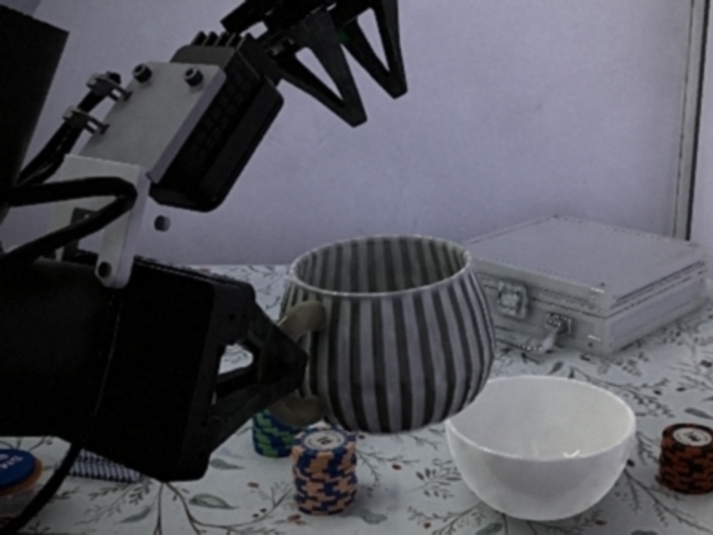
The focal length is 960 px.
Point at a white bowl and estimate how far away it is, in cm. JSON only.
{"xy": [583, 442], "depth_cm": 65.5}
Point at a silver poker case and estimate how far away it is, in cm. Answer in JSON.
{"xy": [574, 305], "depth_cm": 86.0}
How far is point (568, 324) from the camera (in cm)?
86.3
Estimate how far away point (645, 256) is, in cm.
94.1
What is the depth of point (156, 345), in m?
0.311
